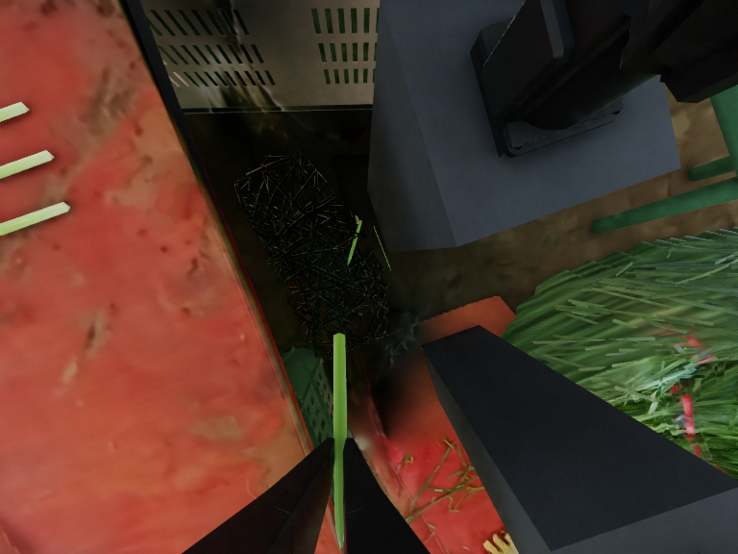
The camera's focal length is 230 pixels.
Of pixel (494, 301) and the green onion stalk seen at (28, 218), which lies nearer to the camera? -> The nearer one is the green onion stalk seen at (28, 218).
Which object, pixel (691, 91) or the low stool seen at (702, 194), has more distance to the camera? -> the low stool seen at (702, 194)
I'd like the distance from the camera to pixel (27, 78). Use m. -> Maybe 0.120 m.
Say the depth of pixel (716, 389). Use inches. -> It's roughly 13.8 in from the lens.
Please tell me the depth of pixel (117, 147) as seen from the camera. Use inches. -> I'd say 4.9 in.
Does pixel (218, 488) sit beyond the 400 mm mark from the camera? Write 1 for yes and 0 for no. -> 0
